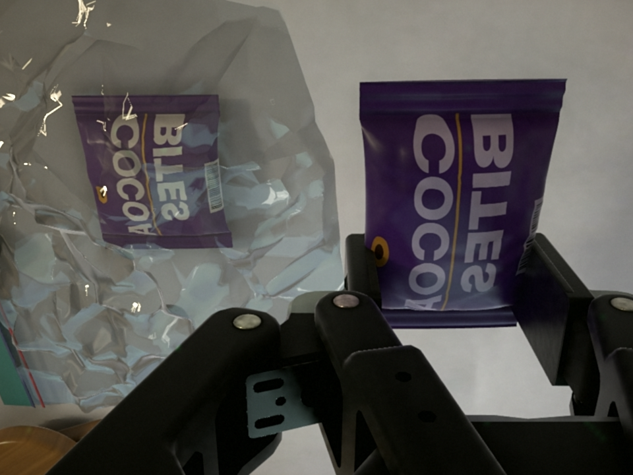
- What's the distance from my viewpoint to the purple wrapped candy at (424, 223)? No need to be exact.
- Roughly 6 inches.
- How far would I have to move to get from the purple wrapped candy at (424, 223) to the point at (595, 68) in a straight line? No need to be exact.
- Roughly 4 inches.
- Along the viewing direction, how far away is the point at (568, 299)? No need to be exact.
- Roughly 5 inches.
